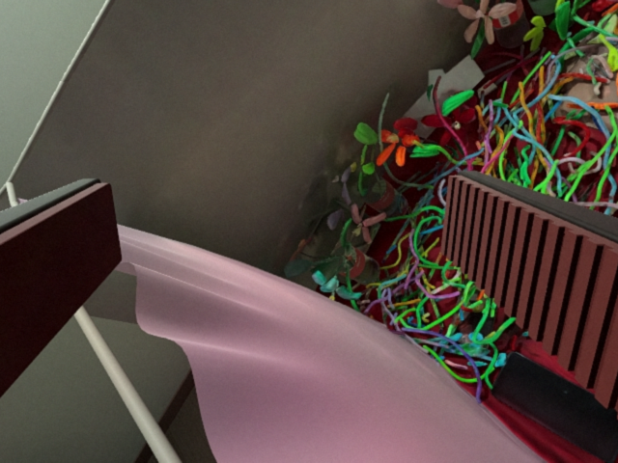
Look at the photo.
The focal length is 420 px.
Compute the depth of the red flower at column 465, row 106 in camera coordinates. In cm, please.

83.0 cm

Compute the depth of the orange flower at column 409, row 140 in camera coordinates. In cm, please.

75.2 cm

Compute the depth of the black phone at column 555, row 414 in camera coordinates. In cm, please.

61.8 cm

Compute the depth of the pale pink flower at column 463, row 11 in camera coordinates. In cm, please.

76.2 cm

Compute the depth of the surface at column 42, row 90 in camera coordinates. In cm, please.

122.0 cm

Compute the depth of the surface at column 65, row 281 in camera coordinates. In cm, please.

7.9 cm

